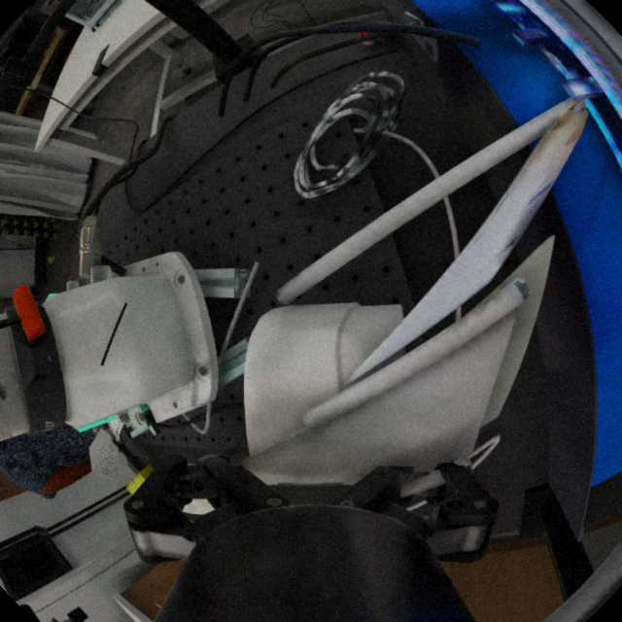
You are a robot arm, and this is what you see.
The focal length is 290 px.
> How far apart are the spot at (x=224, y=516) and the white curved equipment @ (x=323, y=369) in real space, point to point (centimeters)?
7.7 cm.
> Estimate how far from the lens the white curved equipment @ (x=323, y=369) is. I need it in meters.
0.130 m.
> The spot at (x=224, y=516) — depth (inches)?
3.2 in.
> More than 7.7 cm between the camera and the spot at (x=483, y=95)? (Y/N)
Y.
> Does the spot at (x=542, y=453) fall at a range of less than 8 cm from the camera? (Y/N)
N.
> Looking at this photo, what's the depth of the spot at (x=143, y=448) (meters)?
0.377 m.
